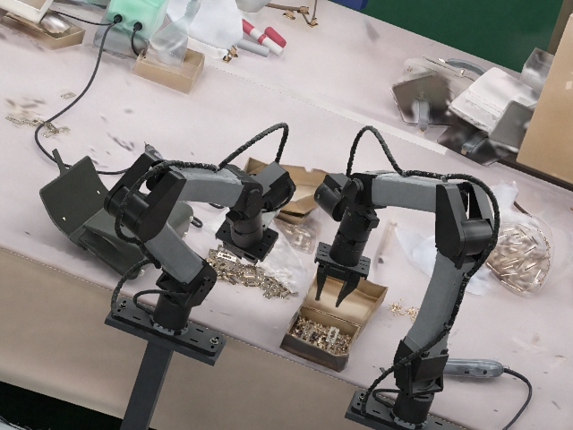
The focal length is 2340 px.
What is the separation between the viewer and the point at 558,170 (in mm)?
5248

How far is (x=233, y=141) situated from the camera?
4.96m

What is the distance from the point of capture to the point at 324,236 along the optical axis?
15.454 ft

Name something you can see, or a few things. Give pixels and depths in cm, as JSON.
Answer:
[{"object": "grey electric screwdriver", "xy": [466, 368], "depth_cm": 436.5}]

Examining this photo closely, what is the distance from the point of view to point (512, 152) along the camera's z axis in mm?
5283

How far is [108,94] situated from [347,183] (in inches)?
38.92

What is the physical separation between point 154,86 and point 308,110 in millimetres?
362

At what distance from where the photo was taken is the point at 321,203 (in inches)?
166.95

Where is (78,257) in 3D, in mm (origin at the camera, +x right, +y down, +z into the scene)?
(-387, 79, 4350)

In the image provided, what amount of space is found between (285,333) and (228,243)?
221mm

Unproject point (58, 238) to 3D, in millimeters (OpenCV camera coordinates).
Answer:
(-428, 45, 4389)

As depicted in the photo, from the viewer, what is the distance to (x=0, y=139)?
183.57 inches

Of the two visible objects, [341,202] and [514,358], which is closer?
[341,202]

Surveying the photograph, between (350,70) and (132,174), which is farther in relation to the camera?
(350,70)

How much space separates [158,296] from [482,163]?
1165 millimetres

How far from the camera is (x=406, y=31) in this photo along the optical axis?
578.1cm

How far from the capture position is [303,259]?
15.098ft

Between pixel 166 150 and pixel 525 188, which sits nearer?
pixel 166 150
